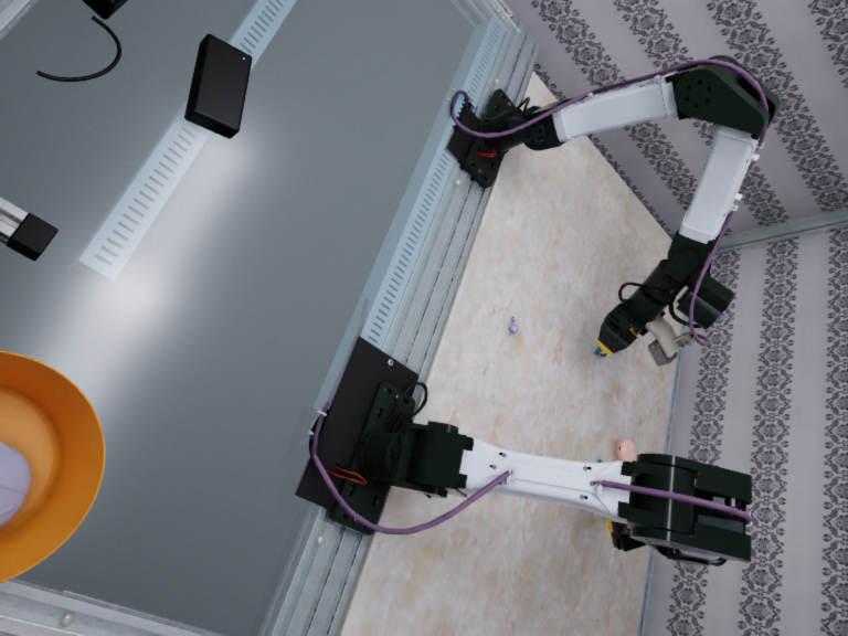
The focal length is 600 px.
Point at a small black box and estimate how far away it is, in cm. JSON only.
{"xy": [216, 77], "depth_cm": 72.8}
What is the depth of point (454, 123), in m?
1.055
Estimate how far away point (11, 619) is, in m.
0.551
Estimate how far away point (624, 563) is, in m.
1.205
